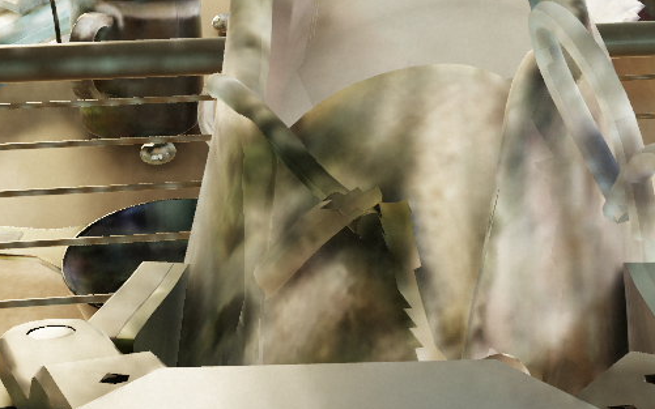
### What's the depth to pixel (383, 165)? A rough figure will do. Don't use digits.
Eighteen centimetres.

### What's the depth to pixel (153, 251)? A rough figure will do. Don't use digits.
Sixty-three centimetres.

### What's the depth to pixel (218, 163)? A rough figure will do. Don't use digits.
Twenty centimetres.

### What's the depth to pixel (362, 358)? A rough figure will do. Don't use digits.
Seventeen centimetres.

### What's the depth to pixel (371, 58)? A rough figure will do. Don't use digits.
Thirty centimetres.

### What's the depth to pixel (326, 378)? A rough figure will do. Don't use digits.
Seven centimetres.

